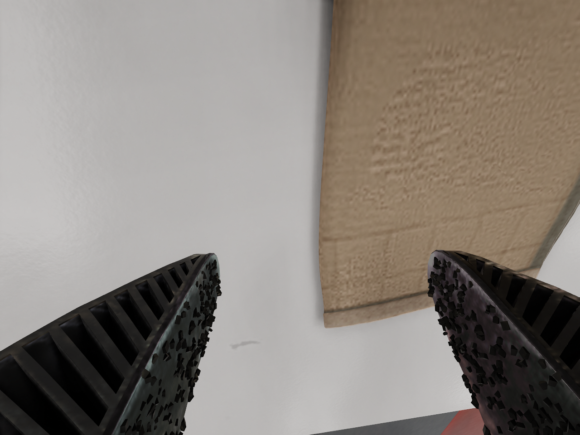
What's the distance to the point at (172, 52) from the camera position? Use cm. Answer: 12.4 centimetres.
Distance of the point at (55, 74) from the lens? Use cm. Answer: 12.0 centimetres.
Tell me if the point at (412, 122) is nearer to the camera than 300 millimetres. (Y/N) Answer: Y.
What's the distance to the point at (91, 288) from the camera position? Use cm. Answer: 17.4 centimetres.
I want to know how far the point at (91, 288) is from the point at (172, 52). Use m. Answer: 0.121 metres.
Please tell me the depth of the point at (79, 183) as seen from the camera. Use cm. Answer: 14.3 centimetres.
